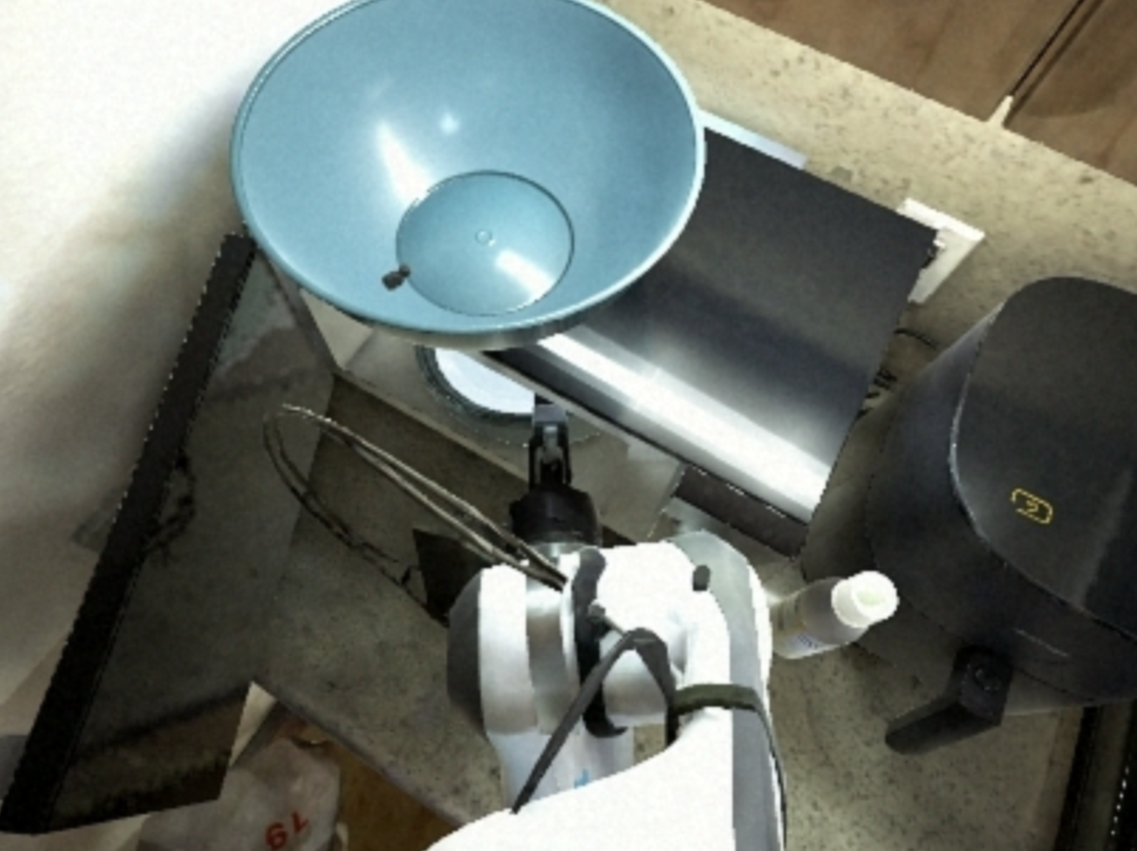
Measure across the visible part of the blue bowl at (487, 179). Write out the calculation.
True size ≈ 29.8 cm
Edge pixels: (229, 163), (703, 163)
Size in the image = 703 - 229 = 474 px
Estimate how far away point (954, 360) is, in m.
0.583
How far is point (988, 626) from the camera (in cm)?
53.8
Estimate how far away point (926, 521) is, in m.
0.529
